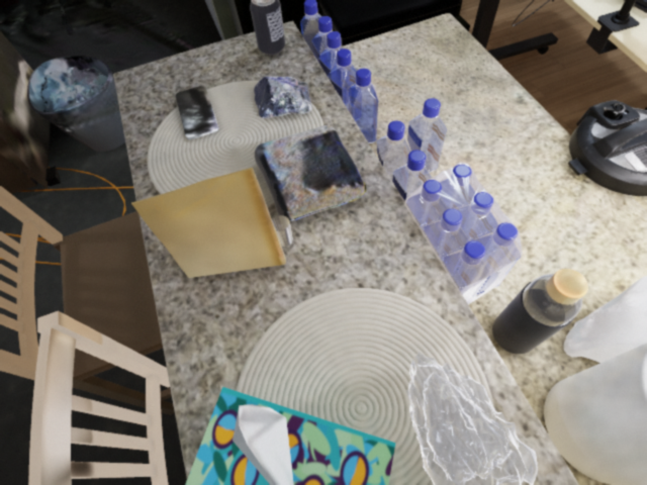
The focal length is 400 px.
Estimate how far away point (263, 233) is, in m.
0.604
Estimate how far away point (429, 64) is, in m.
1.076
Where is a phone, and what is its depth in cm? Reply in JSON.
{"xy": [189, 108], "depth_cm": 86.5}
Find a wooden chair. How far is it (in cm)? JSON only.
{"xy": [43, 431], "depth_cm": 49.1}
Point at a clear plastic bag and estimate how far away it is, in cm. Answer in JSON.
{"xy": [468, 417], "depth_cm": 43.9}
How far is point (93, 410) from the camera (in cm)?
60.8
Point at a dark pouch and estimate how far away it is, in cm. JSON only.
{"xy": [297, 165], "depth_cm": 71.1}
